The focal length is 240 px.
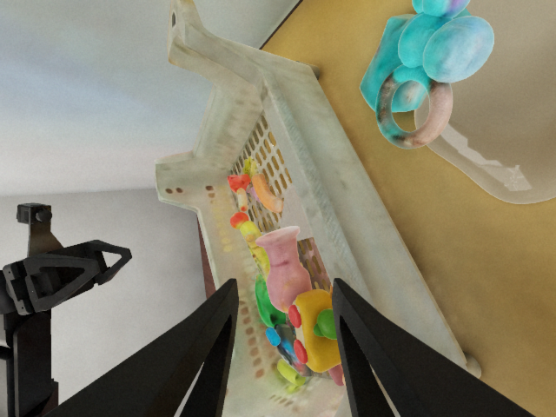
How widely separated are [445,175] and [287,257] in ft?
0.547

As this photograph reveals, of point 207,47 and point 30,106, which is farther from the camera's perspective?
point 30,106

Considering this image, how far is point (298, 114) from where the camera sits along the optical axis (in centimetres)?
22.0

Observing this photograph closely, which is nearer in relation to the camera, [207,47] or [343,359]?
[343,359]

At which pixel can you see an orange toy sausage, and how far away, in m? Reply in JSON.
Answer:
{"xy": [268, 196], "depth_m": 0.325}

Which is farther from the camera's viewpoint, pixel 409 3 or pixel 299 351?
pixel 299 351

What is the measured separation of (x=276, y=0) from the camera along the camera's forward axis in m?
0.300

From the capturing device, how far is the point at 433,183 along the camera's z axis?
0.199 m

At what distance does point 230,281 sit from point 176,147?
0.955 m

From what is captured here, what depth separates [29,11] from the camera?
0.280 metres

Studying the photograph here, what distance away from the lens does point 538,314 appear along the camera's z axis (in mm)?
156

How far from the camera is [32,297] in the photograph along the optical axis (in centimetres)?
28.9

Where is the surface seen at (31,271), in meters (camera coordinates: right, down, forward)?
(-0.289, 0.074, 0.286)

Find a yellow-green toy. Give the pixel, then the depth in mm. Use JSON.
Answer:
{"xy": [249, 166], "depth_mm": 376}

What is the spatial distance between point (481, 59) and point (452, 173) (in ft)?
0.311

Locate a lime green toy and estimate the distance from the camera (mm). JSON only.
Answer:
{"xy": [293, 378], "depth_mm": 308}

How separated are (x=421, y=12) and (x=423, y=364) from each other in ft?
0.672

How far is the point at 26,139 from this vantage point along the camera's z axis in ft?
2.253

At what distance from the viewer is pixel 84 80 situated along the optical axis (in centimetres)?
42.8

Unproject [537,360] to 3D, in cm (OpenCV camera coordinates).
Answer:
(16.9, 9.9, 15.9)
